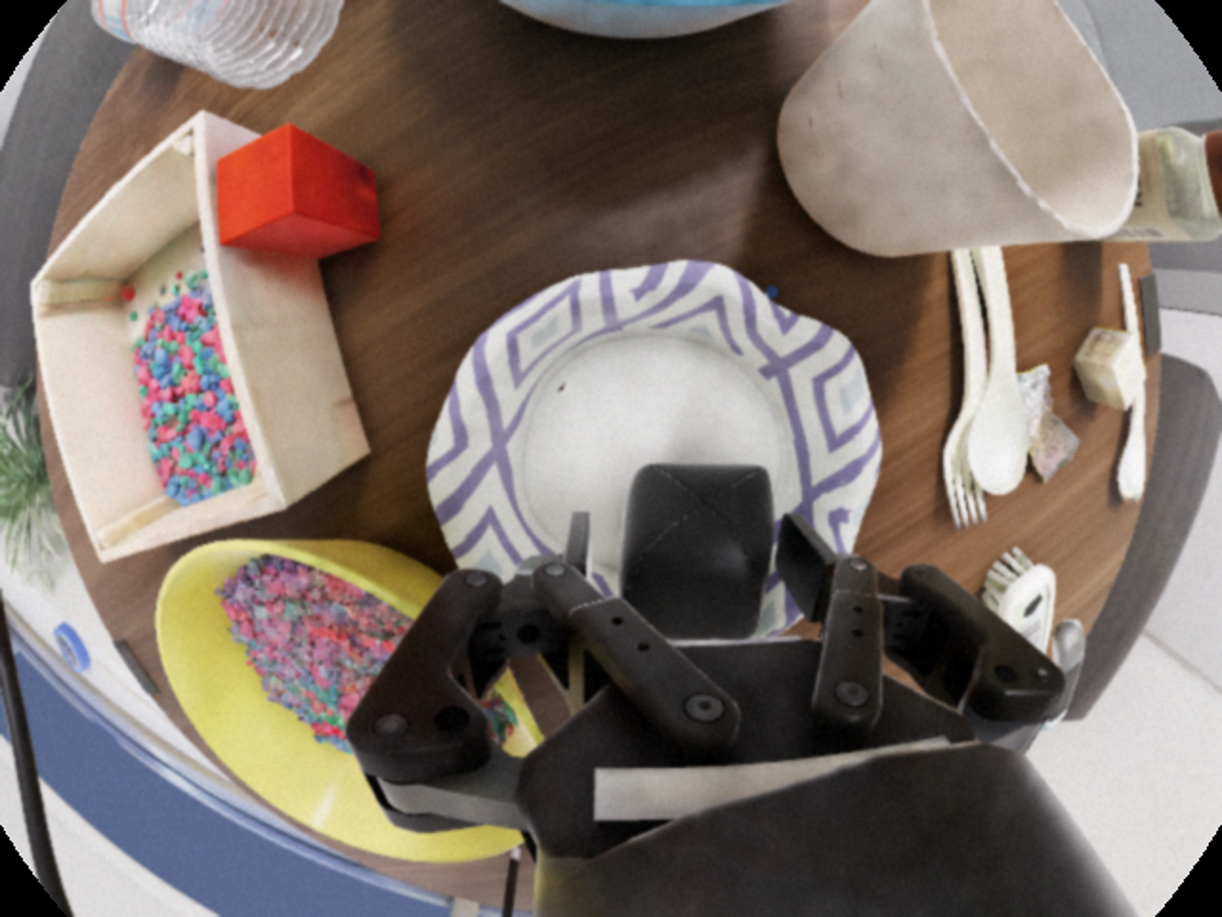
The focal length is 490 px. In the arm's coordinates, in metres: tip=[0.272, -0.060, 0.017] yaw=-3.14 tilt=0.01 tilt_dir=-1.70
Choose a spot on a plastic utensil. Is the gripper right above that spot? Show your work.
Plastic utensil: pixel (976, 371)
Spot straight below the gripper: (678, 512)
Offset right in the picture ≈ 0.124 m
Offset up in the picture ≈ 0.066 m
Picture right, in the arm's axes = (cos(yaw), sin(yaw)) = (cos(-3.14), sin(-3.14)) = (-1.000, -0.002)
Picture up, in the arm's axes = (-sin(yaw), cos(yaw)) = (0.002, -1.000)
Move = offset right × picture right + offset up × picture up = 0.124 × (-1.000, -0.002) + 0.066 × (0.002, -1.000) = (-0.124, -0.066) m
Target = tip + move = (0.272, -0.060) + (-0.124, -0.066) = (0.148, -0.126) m
Distance to move = √((-0.124)² + (-0.066)²) = 0.140 m
Lined up (within 0.02 m)? 0.140 ≥ 0.02, so no
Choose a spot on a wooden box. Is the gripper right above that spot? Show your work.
Wooden box: pixel (168, 232)
Spot straight below the gripper: (678, 512)
Offset right in the picture ≈ -0.225 m
Offset up in the picture ≈ 0.122 m
Picture right, in the arm's axes = (cos(yaw), sin(yaw)) = (cos(-3.14), sin(-3.14)) = (-1.000, -0.002)
Picture up, in the arm's axes = (-sin(yaw), cos(yaw)) = (0.002, -1.000)
Move = offset right × picture right + offset up × picture up = -0.225 × (-1.000, -0.002) + 0.122 × (0.002, -1.000) = (0.225, -0.122) m
Target = tip + move = (0.272, -0.060) + (0.225, -0.122) = (0.497, -0.182) m
Distance to move = √(0.225² + (-0.122)²) = 0.256 m
Lined up (within 0.02 m)? 0.256 ≥ 0.02, so no
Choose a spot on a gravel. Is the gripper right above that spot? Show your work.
Gravel: pixel (191, 384)
Spot straight below the gripper: (678, 512)
Offset right in the picture ≈ -0.209 m
Offset up in the picture ≈ 0.052 m
Picture right, in the arm's axes = (cos(yaw), sin(yaw)) = (cos(-3.14), sin(-3.14)) = (-1.000, -0.002)
Picture up, in the arm's axes = (-sin(yaw), cos(yaw)) = (0.002, -1.000)
Move = offset right × picture right + offset up × picture up = -0.209 × (-1.000, -0.002) + 0.052 × (0.002, -1.000) = (0.209, -0.052) m
Target = tip + move = (0.272, -0.060) + (0.209, -0.052) = (0.481, -0.112) m
Distance to move = √(0.209² + (-0.052)²) = 0.215 m
Lined up (within 0.02 m)? 0.215 ≥ 0.02, so no
